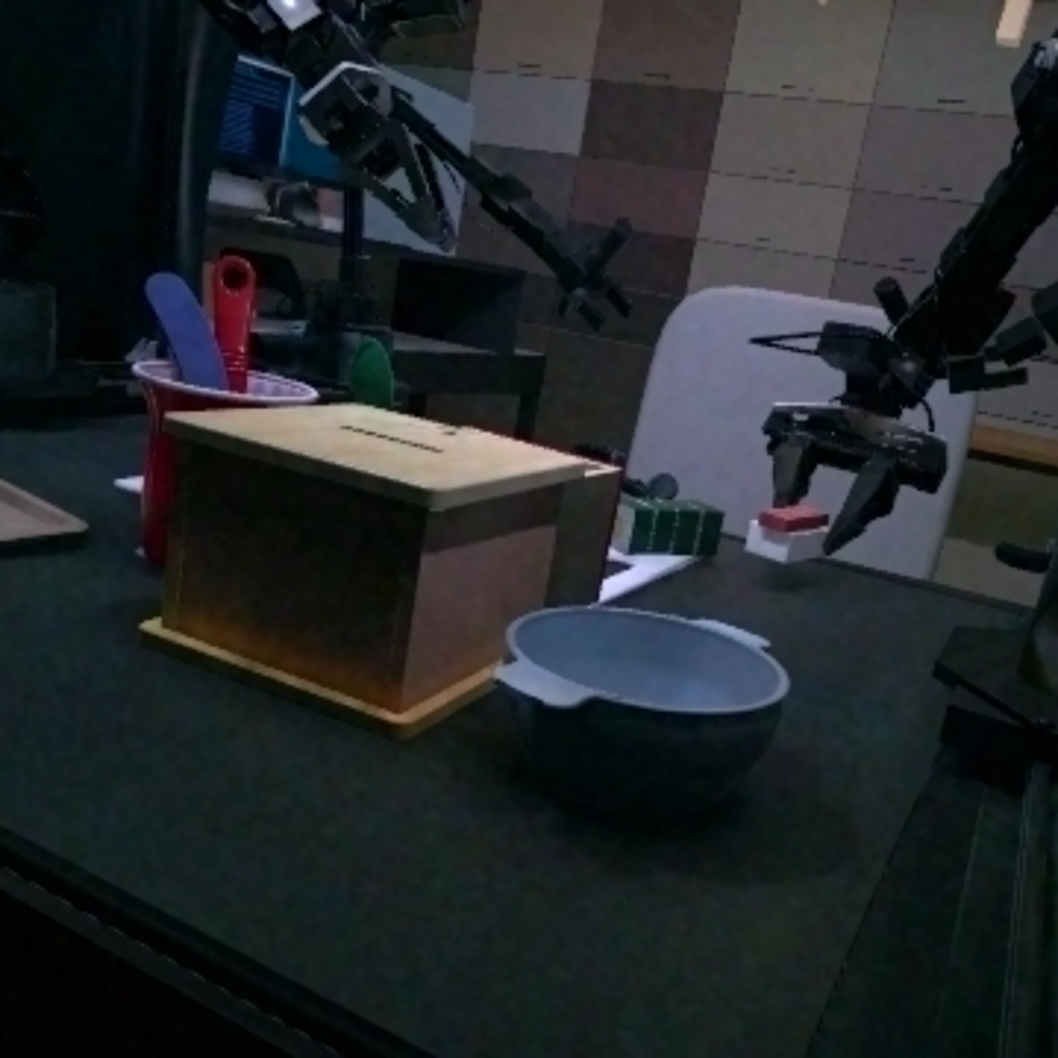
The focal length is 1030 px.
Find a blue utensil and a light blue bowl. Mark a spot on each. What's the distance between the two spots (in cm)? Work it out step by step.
Blue utensil: at (192, 321), depth ≈ 60.4 cm
Light blue bowl: at (700, 692), depth ≈ 48.1 cm
Gap in the image plane ≈ 34.5 cm
Depth gap = 60.4 − 48.1 = 12.3 cm
Total distance = √(gap in the image plane² + depth gap²) = √(34.5² + 12.3²) = 36.6 cm
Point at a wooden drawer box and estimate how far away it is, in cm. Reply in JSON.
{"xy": [277, 509], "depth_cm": 44.5}
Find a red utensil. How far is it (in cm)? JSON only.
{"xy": [236, 310], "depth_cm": 62.8}
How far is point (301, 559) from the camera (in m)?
0.44
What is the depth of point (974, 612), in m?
0.82
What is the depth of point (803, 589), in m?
0.80
